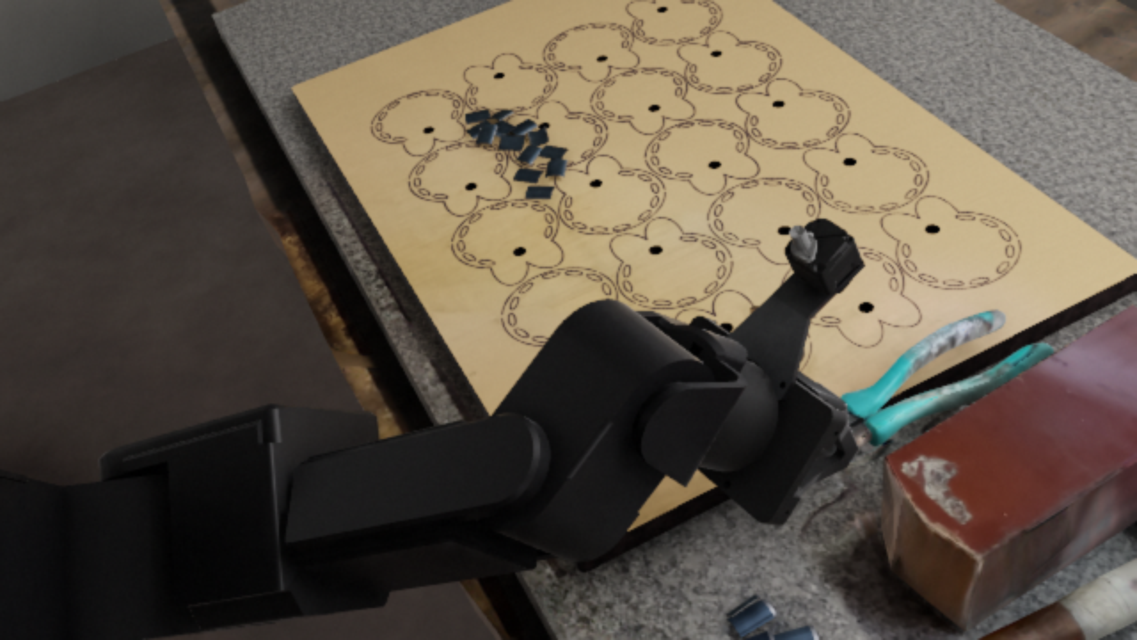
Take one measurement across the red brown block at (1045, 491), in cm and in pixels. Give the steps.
Physical span ≈ 9.8 cm
Edges: (986, 394), (1084, 554)
Span in pixels = √((1084 - 986)² + (554 - 394)²) = 188 px
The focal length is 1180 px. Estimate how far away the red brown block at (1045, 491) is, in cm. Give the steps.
Distance = focal length · physical span / span in pixels = 1180 · 9.8 / 188 = 61.5 cm
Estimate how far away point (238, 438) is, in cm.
58.9
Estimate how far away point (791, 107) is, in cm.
93.3
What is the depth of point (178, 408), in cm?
225.2
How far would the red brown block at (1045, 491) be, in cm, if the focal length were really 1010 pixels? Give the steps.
Distance = focal length · physical span / span in pixels = 1010 · 9.8 / 188 = 52.6 cm
